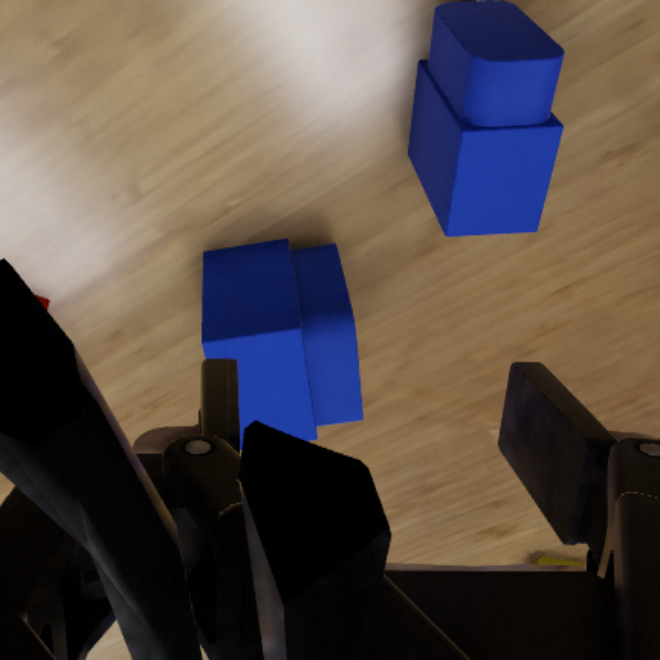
- Suppose you drive the end effector forward by 4 centimeters. Would you still come up short of the small blue toy block at [480, 46]? Yes or no?
- yes
- Point [576, 185] closer than 40 centimeters to the fingertips? Yes or no?
- yes
- Distance the end effector must still advance to draw level with point [564, 287]?
- 17.4 centimeters
- With 10 centimeters more along my pointing direction, would I still be short of point [624, 330]? Yes or no?
- yes
